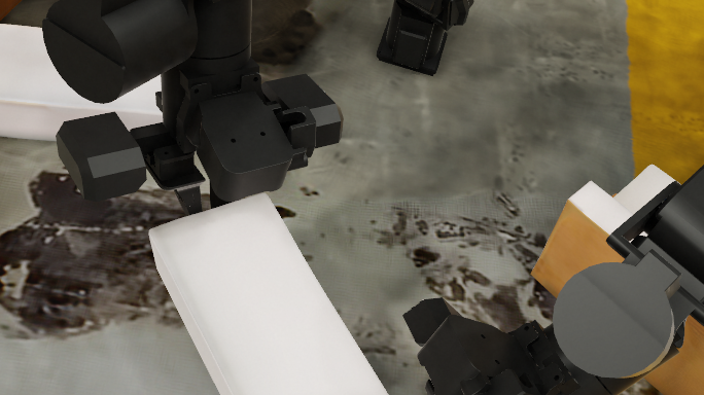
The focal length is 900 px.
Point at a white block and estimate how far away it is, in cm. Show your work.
Pixel: (251, 340)
Edges: (218, 390), (345, 325)
Size in the image = √((345 − 218)² + (390 − 325)²) = 143 px
Physical size ≈ 9.5 cm
Depth = focal length × physical size ÷ size in the image = 900 × 9.5 ÷ 143 = 59.8 cm
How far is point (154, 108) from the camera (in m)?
0.78
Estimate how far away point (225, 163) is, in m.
0.54
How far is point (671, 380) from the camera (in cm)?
75.1
